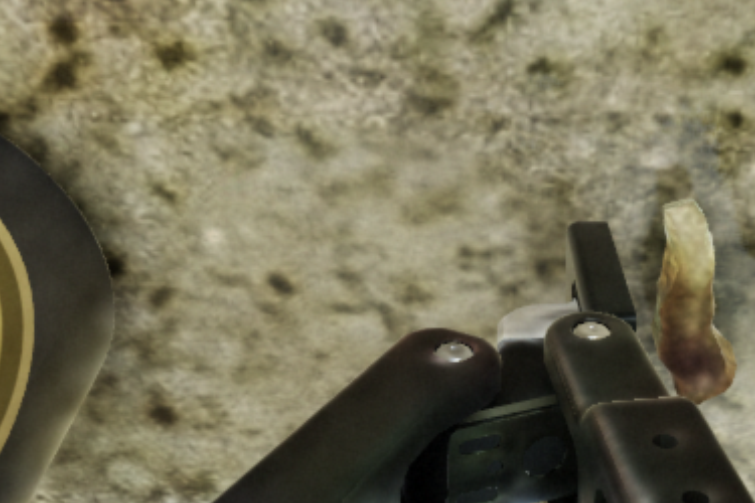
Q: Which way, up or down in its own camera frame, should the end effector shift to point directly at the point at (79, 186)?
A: up
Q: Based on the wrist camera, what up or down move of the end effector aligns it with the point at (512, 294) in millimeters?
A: 10 millimetres down
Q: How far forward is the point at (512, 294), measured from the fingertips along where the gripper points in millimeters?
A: approximately 10 millimetres
